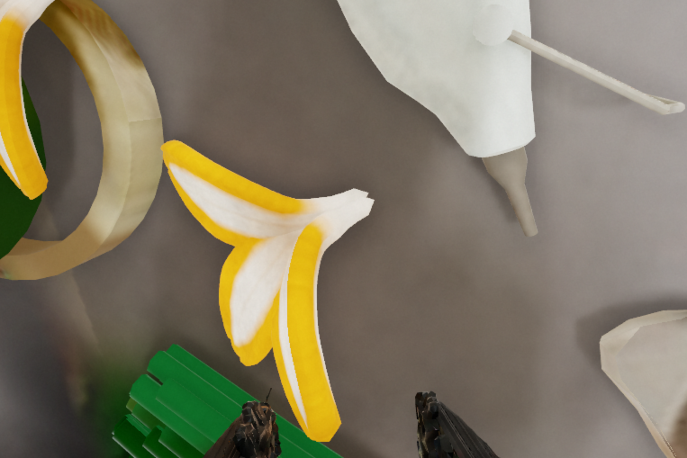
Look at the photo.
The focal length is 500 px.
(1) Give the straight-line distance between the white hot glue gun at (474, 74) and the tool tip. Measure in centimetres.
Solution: 6.6 cm
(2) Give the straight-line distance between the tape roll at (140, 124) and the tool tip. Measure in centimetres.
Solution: 7.8 cm
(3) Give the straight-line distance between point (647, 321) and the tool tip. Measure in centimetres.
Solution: 5.9 cm
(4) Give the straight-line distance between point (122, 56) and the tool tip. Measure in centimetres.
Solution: 9.3 cm
